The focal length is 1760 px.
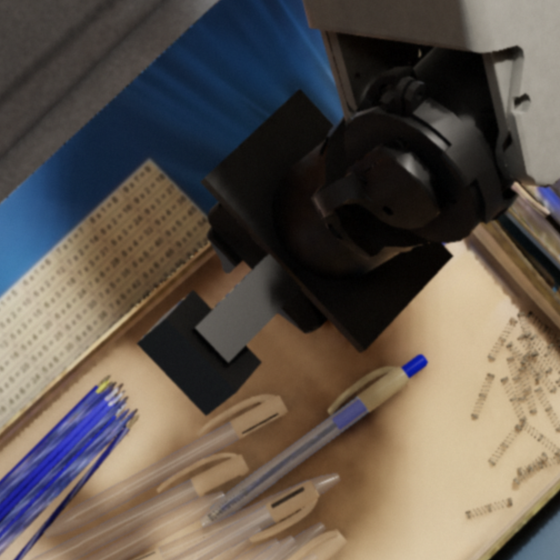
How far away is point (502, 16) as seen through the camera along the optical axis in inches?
23.73

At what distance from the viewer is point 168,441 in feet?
2.895

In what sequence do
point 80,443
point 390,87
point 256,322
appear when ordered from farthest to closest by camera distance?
1. point 80,443
2. point 256,322
3. point 390,87

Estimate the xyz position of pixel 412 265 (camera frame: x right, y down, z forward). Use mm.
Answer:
(59, -7, 785)

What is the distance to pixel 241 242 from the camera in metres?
0.778

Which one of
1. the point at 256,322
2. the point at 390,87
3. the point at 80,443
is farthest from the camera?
the point at 80,443

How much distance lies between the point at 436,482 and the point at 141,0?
38.2cm

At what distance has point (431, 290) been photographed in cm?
88.8

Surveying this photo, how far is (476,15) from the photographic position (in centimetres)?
59.8

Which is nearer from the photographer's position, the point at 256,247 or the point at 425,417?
the point at 256,247

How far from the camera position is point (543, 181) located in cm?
63.7

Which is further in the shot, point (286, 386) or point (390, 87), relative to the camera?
point (286, 386)

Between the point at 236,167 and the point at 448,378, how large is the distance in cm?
18.6

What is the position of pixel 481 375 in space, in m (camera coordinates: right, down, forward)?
(0.101, 0.048, 0.884)

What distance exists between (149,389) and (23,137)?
264 mm

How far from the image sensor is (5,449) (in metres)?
0.882

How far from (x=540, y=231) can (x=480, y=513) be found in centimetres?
14.4

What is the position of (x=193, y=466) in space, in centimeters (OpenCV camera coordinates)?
(-4.2, 9.2, 87.3)

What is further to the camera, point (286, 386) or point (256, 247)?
point (286, 386)

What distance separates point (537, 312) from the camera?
887mm

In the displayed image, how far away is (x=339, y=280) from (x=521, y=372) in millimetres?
155

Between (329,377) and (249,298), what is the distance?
0.526 feet

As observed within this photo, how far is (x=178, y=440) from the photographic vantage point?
88.2 cm
